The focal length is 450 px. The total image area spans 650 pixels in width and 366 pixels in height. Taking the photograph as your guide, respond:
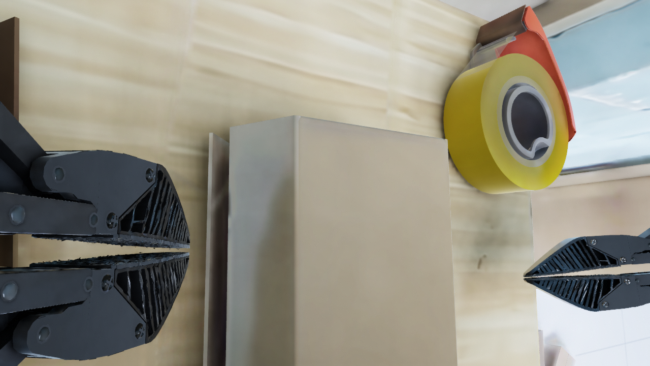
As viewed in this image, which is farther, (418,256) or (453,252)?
(453,252)

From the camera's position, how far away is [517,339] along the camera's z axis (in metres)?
0.468

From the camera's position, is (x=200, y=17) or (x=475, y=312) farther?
(x=475, y=312)

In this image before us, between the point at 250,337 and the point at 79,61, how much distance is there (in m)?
0.197

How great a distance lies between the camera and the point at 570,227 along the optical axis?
5.247 ft

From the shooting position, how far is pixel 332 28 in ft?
1.272

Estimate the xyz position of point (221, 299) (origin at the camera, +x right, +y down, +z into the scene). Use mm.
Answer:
(-66, 74, 290)

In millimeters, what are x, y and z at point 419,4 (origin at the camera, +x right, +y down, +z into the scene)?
(93, -176, 448)

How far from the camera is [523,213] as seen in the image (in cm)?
49.8

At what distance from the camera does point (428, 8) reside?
1.493ft

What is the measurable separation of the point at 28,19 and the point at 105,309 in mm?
226

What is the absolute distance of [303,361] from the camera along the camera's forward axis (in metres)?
0.230

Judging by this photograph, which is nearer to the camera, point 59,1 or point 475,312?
point 59,1

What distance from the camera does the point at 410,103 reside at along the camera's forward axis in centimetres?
42.6

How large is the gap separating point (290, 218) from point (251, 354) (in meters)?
0.076

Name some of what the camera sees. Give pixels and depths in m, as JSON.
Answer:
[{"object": "tape dispenser", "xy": [502, 102], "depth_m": 0.420}]

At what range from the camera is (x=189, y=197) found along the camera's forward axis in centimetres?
30.6

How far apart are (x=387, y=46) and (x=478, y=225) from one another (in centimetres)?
19.8
